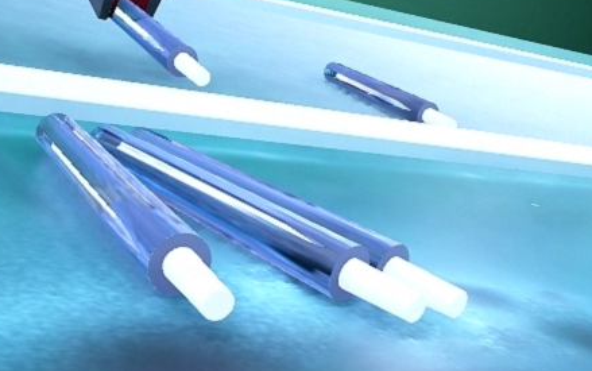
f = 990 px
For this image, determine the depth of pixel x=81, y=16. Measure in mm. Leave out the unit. 666
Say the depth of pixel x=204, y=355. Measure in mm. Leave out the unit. 209
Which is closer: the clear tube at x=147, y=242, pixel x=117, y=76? clear tube at x=147, y=242
